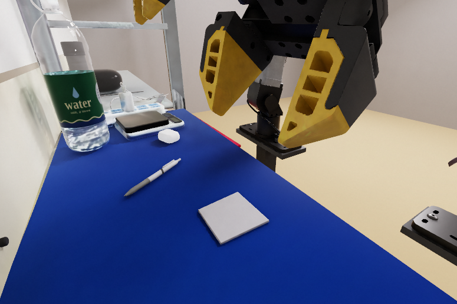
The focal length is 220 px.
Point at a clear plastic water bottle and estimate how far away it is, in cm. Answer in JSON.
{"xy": [62, 49], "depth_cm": 45.0}
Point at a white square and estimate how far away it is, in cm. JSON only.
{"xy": [226, 217], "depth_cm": 32.8}
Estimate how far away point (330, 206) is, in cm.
144.6
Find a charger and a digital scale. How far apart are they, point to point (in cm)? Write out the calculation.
Charger: pixel (123, 98), depth: about 72.0 cm
Digital scale: pixel (143, 122), depth: about 64.4 cm
Offset across the image: about 12.9 cm
Depth offset = 72.0 - 64.4 = 7.6 cm
Distance = sqrt(offset across the image^2 + depth offset^2) = sqrt(12.9^2 + 7.6^2) = 15.0 cm
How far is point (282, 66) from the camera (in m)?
0.519
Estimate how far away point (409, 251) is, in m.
1.123
